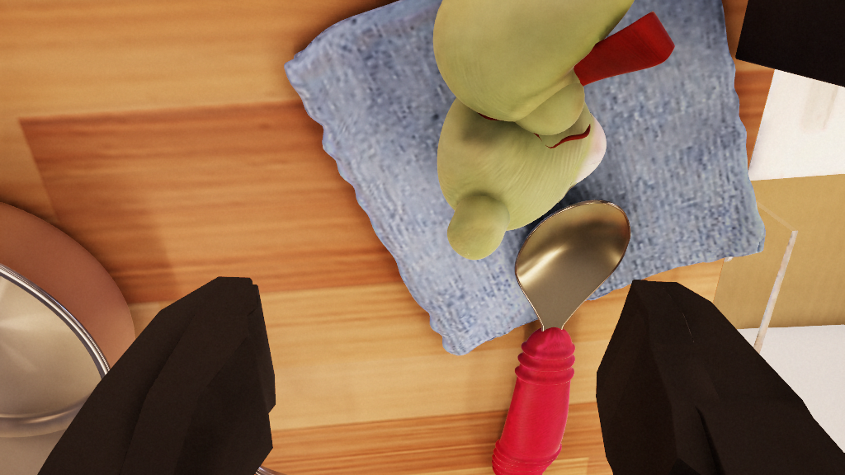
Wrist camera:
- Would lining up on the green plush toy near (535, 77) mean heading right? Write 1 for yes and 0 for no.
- 1
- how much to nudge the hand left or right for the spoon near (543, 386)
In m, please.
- Right 0.036m
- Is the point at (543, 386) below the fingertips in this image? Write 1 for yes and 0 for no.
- 1
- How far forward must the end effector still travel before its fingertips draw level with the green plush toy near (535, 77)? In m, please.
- Approximately 0.027m
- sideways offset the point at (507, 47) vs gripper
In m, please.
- Right 0.011m
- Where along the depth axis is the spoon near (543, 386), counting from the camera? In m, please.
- Approximately 0.184m
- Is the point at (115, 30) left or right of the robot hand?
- Left
